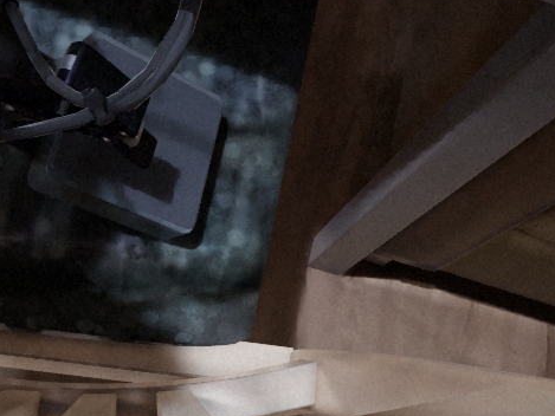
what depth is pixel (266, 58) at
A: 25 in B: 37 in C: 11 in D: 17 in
A
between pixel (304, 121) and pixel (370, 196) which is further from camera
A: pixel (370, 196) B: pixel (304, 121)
B
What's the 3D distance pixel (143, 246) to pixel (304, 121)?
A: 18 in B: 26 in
B
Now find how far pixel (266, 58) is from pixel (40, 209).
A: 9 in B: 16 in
A
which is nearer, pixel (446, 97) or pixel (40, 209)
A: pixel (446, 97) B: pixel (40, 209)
B
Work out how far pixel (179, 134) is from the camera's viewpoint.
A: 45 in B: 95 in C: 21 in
C
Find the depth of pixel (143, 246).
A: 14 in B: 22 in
B
